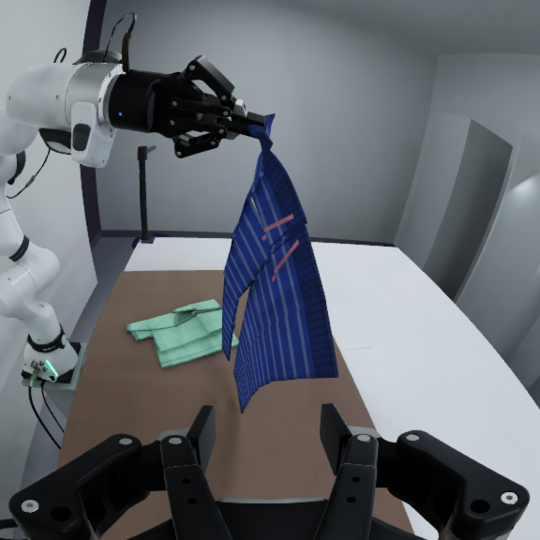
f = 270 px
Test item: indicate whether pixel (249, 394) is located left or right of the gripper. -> left
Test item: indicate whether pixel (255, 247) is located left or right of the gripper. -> left
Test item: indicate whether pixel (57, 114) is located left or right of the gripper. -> left
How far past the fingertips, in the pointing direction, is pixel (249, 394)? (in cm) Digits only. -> 33.8
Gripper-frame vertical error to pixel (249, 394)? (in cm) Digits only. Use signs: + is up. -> -12.4
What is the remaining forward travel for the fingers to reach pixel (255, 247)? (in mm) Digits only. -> 210
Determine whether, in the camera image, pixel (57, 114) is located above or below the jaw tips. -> above
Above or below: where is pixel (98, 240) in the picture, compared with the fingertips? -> above
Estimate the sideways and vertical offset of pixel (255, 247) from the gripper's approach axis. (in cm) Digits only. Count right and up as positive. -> [-1.3, 12.4]
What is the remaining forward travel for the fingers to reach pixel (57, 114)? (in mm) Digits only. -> 67
